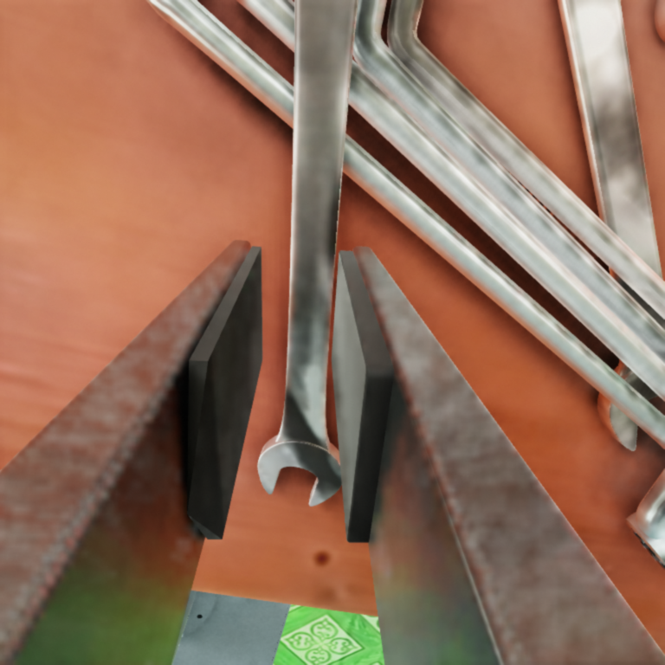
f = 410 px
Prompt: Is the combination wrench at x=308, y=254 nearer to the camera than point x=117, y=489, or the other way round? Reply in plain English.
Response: Point x=117, y=489, it seems.

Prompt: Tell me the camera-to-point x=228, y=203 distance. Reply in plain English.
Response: 105 mm from the camera.

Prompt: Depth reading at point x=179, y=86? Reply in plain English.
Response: Point x=179, y=86 sits about 97 mm away.

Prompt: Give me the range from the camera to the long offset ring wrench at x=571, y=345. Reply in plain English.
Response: Looks like 101 mm.

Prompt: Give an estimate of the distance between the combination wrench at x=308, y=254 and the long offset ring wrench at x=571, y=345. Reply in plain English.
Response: Close to 69 mm.

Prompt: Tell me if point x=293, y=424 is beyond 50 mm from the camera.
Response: Yes.

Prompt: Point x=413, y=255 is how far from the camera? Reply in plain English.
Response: Maybe 111 mm.

